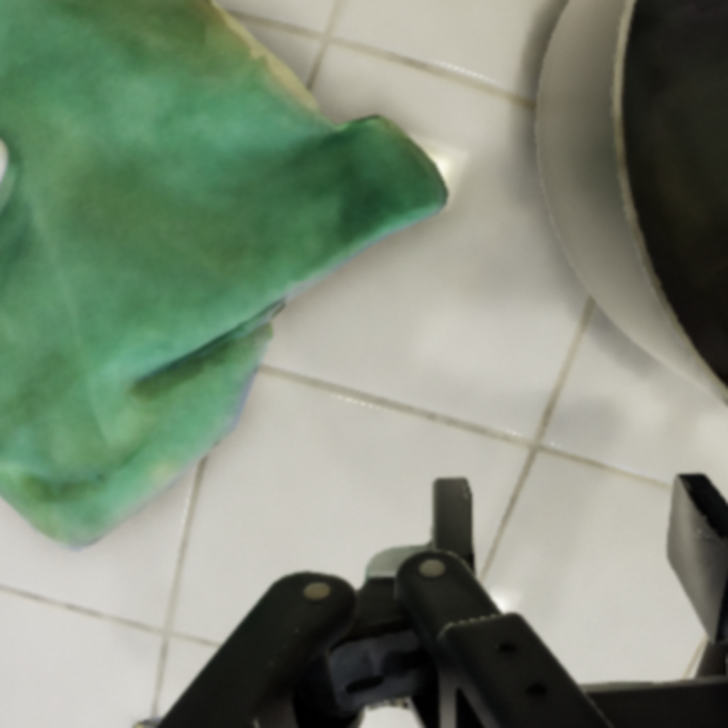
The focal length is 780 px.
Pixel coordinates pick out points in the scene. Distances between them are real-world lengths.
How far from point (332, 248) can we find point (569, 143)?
0.259ft

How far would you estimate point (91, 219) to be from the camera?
0.230m

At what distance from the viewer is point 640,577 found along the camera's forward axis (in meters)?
0.283

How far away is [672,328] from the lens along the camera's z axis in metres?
0.174

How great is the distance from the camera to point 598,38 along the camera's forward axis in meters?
0.174

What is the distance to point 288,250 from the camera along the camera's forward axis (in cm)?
24.0

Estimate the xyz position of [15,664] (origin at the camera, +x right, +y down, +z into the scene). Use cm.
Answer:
(-14.9, 11.8, 28.8)

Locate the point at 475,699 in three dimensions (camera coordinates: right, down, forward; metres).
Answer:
(0.013, 0.040, 0.087)

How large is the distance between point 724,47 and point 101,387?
23.8 centimetres

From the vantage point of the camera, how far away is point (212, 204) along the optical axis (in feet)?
0.767

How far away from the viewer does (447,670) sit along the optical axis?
9.7 centimetres

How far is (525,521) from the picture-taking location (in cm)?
27.7

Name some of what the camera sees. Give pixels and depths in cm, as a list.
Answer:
- green cloth [99, 311]: 23.9 cm
